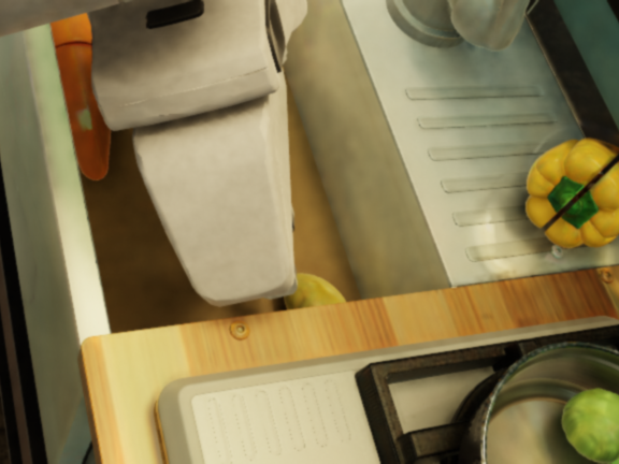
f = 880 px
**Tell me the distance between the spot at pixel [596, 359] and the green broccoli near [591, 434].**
2.9 cm

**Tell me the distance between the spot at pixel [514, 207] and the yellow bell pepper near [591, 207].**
4.4 cm

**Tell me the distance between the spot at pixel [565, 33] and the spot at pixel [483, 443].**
27.2 cm

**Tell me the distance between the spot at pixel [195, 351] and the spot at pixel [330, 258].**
15.9 cm

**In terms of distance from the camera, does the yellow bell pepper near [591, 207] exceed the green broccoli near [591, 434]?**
Yes

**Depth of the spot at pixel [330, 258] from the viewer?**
48.3 cm

